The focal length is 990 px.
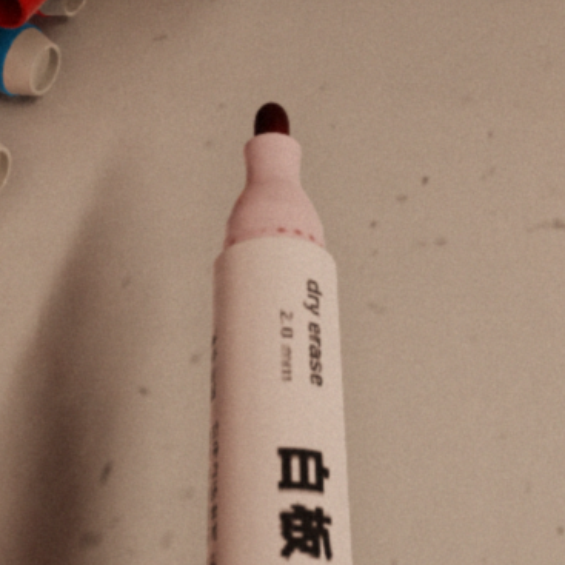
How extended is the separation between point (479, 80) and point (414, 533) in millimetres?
103

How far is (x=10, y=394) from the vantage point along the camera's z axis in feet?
0.58

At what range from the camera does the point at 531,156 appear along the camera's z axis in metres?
0.21

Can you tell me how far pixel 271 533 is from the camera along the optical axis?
0.10m

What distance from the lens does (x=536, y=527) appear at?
0.553ft

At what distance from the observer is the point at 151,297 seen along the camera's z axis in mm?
189

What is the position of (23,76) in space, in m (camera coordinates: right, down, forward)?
(-0.052, -0.042, 0.201)

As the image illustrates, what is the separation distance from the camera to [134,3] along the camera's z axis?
227 mm

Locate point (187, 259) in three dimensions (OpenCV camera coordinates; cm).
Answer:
(-1.8, -0.5, 19.3)

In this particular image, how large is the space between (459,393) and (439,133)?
6.0 cm

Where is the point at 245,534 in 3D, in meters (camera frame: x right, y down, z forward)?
(-0.004, 0.026, 0.102)

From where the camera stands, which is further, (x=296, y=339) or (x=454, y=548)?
(x=454, y=548)

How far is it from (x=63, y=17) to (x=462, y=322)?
11.4cm

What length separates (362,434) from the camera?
17.6 centimetres

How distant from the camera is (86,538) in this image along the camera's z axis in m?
0.17

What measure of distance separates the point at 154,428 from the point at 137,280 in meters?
0.03

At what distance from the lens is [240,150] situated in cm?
20.7

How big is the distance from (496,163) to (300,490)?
0.12 meters
